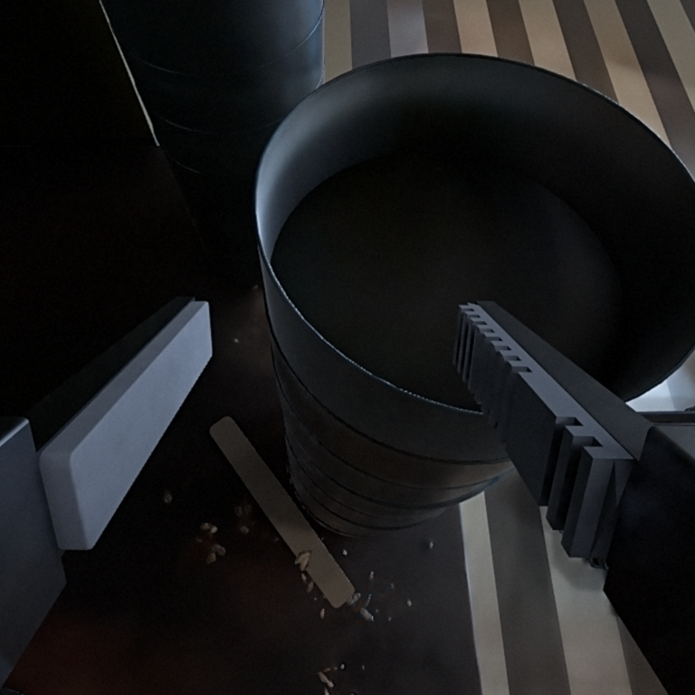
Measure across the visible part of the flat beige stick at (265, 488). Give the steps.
True span: about 22.4 cm
Edge pixels: (218, 420), (345, 601)
Apparent span = sqrt((345 - 218)^2 + (601 - 420)^2) = 221 px
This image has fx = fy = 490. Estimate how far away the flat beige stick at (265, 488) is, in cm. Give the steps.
Depth = focal length * true span / apparent span = 490 * 22.4 / 221 = 49.7 cm
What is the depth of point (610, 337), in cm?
19.4
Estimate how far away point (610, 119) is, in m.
0.188
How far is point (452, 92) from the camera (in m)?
0.208
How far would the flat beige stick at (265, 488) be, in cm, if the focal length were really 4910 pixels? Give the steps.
Depth = focal length * true span / apparent span = 4910 * 22.4 / 221 = 497.7 cm
